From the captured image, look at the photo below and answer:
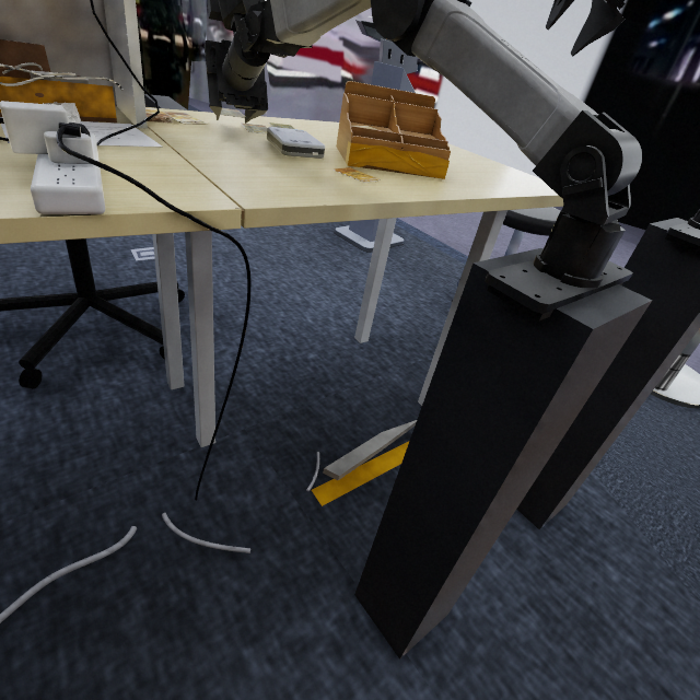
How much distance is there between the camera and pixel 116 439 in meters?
1.123

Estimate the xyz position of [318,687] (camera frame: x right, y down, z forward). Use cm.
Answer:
(-5.5, 59.6, 76.9)

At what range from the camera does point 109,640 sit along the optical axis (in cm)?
77.4

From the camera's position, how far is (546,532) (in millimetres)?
1111

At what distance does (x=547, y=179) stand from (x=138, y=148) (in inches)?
23.20

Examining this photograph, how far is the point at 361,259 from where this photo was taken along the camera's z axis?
2301mm

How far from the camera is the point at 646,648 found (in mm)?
919

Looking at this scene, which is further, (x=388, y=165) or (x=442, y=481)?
(x=388, y=165)

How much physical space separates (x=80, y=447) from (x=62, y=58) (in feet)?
2.761

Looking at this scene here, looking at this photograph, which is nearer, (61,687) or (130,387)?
(61,687)

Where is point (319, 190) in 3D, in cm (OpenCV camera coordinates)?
(-4.5, -23.6, 64.5)

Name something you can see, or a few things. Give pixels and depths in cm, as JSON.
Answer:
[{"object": "card reader", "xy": [303, 146], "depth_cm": 77.7}, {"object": "brown divided box", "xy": [404, 123], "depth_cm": 87.7}]

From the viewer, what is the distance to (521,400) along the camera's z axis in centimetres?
46.9

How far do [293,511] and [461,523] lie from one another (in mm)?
551

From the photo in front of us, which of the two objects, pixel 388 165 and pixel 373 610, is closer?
pixel 388 165

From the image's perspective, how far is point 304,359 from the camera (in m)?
1.526

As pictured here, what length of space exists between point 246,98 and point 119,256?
139.6cm

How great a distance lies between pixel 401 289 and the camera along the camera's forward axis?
209.8 centimetres
